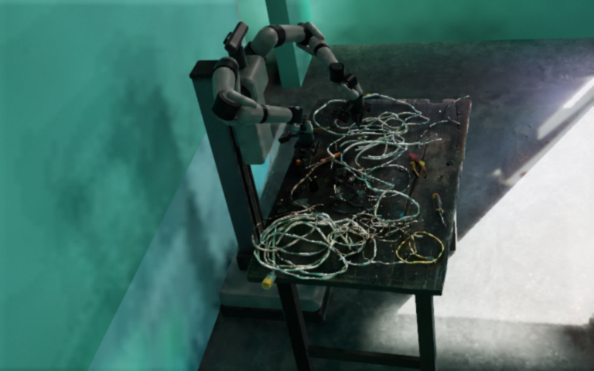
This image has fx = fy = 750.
Need depth of the white cable near (271, 277) from the camera. Give it in m. 2.57 metres.
What depth would a depth sensor at the camera report for the point at (92, 59) in m? 2.39 metres.
How much distance lies between the white cable near (271, 277) and the point at (329, 291), point to point in m? 0.89 metres.
When you look at this picture and think about how far things are from the camera, which would you say is nearer, the point at (78, 199) or the point at (182, 23)? The point at (78, 199).
Would you say the point at (329, 291) sits under 5 metres away from the camera? True or false? True.
